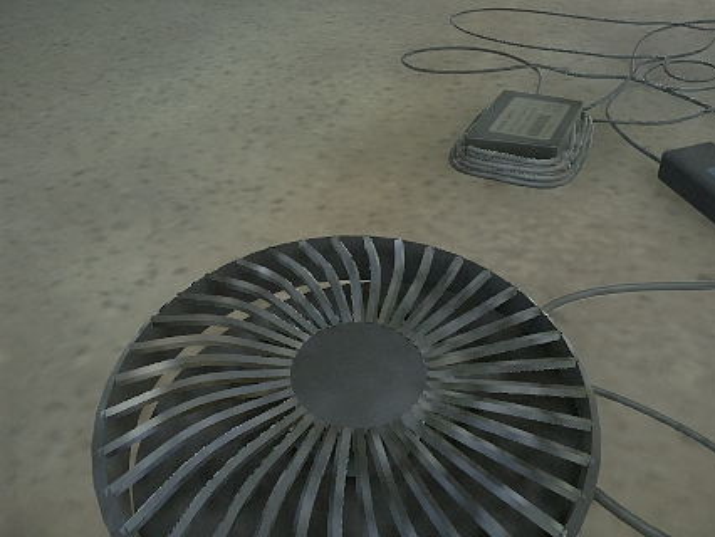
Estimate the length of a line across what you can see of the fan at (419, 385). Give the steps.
True span ~ 20.5 cm
Edges: (104, 385), (590, 385)
Apparent span = 590 - 104 = 486 px
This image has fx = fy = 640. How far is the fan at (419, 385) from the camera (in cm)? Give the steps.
Depth = focal length * true span / apparent span = 640 * 20.5 / 486 = 27.0 cm
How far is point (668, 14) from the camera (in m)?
0.902
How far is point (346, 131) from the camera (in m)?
0.646
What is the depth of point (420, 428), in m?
0.247
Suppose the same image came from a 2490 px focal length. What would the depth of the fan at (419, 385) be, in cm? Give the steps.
Depth = focal length * true span / apparent span = 2490 * 20.5 / 486 = 105.0 cm
